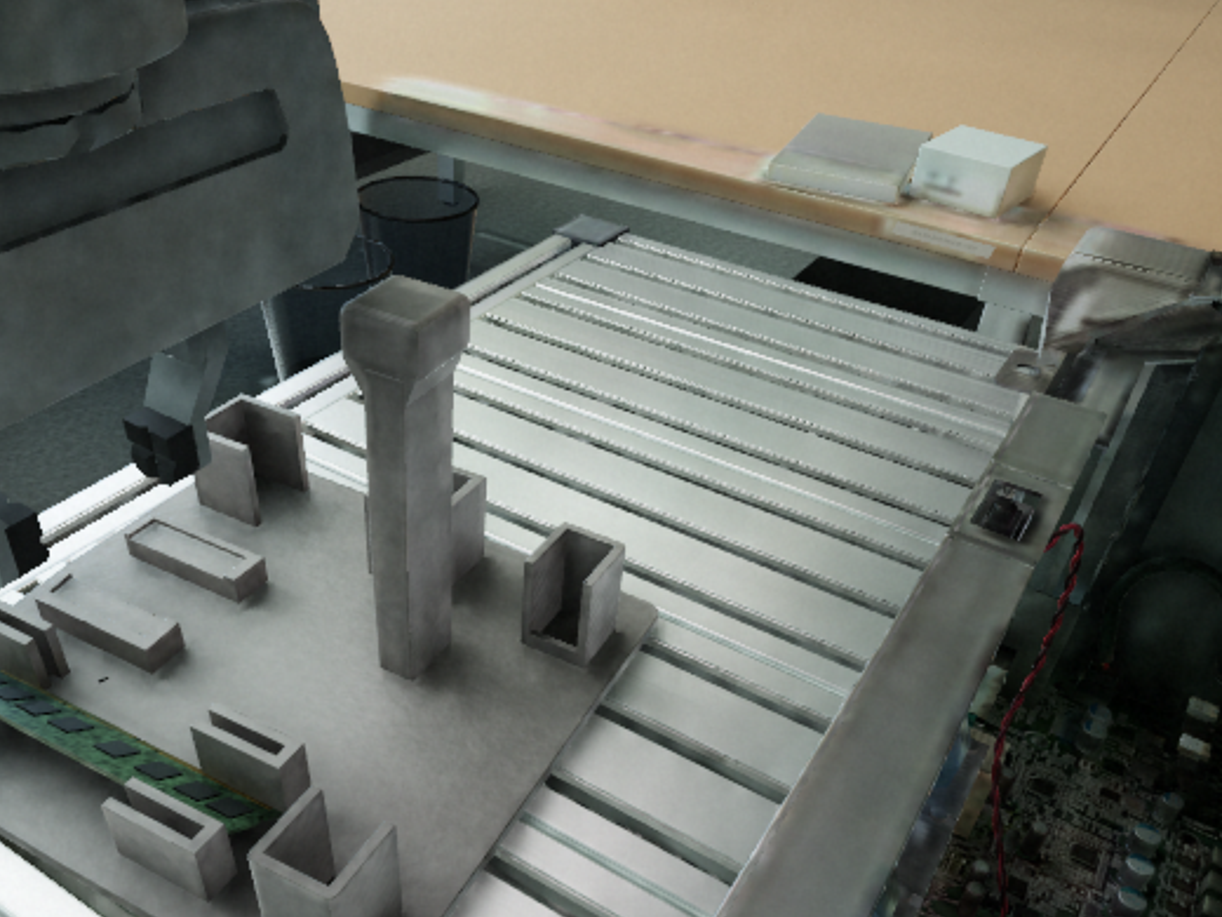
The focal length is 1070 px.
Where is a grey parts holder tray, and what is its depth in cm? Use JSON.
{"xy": [240, 605], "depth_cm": 42.0}
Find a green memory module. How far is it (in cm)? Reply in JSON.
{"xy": [95, 751], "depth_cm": 34.2}
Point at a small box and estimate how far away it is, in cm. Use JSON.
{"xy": [943, 163], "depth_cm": 94.1}
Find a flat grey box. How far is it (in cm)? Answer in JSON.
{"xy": [870, 168], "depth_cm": 98.1}
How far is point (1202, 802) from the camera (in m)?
0.34
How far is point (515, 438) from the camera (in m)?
0.54
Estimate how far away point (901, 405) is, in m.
0.58
